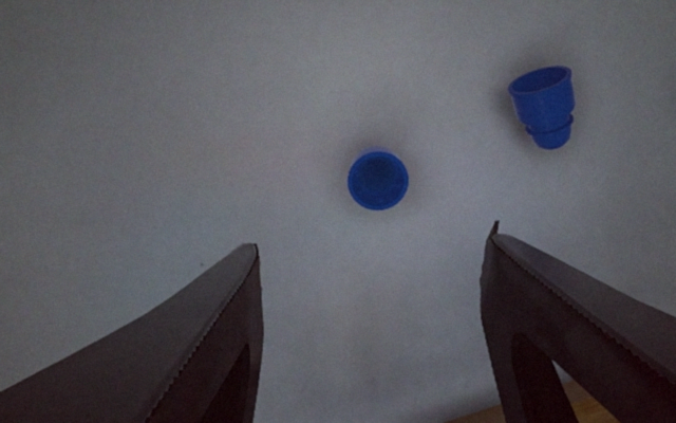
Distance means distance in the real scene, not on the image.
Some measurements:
The spot at pixel column 367, row 199 lies at a distance from the spot at pixel column 83, row 6 of about 3.8 inches.
Along the camera's viewing axis, the spot at pixel column 126, row 14 is 5.8 inches out.
From the camera's viewpoint, the closer of the spot at pixel column 273, row 353 and the spot at pixel column 83, row 6 is the spot at pixel column 83, row 6.
The vector from the spot at pixel column 523, row 359 to the spot at pixel column 402, row 292 has a length of 3.6 inches.
The straight-line distance between the spot at pixel column 273, row 353 and the spot at pixel column 638, row 50 is 5.8 inches.
The estimated depth of the spot at pixel column 523, row 359 from the camera is 3.3 inches.
Seen from the camera, the spot at pixel column 638, row 50 lies at a depth of 5.8 inches.
The camera sees the spot at pixel column 402, row 292 at a depth of 6.9 inches.
